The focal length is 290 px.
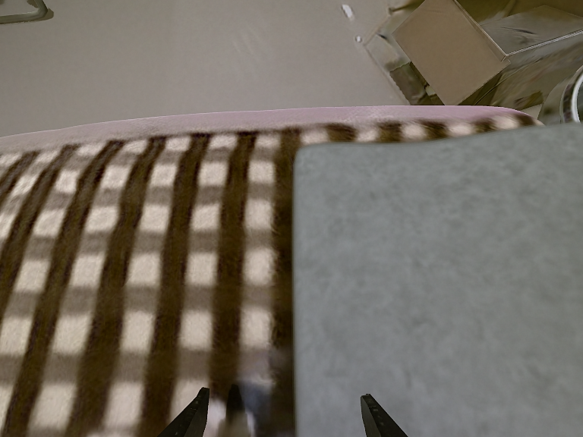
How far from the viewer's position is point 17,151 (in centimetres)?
20.4

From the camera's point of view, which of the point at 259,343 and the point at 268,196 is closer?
the point at 259,343

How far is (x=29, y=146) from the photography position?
0.672 ft

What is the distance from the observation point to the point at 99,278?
0.15m

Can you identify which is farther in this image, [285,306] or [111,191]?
[111,191]

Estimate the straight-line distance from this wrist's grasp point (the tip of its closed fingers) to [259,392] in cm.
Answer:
2.4

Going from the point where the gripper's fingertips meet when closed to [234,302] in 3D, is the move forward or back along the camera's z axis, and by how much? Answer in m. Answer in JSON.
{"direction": "forward", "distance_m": 0.033}

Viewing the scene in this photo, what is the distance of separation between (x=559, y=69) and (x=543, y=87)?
5.3 cm

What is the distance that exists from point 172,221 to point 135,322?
0.06 metres

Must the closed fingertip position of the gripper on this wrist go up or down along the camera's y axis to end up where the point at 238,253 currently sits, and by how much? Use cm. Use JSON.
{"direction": "up", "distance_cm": 5.0}

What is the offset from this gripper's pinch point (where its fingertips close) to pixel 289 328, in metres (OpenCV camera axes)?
(0.002, -0.016, 0.026)

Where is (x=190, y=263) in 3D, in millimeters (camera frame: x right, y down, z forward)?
(-54, 24, 154)

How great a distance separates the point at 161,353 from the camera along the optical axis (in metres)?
0.14

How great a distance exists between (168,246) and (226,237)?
1.26 inches

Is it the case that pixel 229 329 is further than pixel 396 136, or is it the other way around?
pixel 396 136

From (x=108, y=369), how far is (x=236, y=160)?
0.13 metres

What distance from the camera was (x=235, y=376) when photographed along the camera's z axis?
13.5cm

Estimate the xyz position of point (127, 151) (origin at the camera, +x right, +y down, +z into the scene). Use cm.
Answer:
(-10.8, -4.5, 19.0)

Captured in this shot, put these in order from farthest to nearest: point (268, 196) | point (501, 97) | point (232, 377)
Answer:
point (501, 97)
point (268, 196)
point (232, 377)

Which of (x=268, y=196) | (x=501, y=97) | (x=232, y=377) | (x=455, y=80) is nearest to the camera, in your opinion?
(x=232, y=377)

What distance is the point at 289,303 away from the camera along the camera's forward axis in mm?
143

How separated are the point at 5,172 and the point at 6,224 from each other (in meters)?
0.05

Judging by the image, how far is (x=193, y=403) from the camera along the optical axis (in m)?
0.10

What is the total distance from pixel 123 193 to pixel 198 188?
0.146 feet

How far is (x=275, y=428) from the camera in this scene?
12.6 cm

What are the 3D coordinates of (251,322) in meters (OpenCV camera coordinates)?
(-0.020, 0.052, 0.142)

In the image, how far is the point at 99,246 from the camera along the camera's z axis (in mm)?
157
